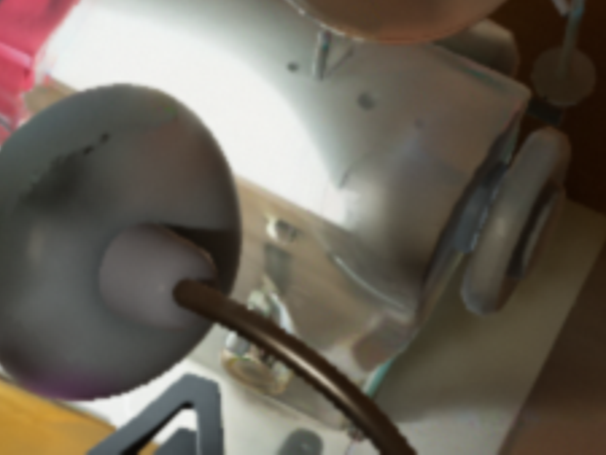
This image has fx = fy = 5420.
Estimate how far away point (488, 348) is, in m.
2.266
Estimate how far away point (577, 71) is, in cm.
232.1
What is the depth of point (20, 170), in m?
2.016
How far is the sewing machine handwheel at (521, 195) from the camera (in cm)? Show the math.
Actual size ≈ 7.8 cm
Edges: (466, 307), (555, 129)
Size in pixels = √((555 − 466)² + (307 − 129)²) = 199 px
Depth = focal length × actual size / size in pixels = 5420 × 7.8 / 199 = 212.4 cm
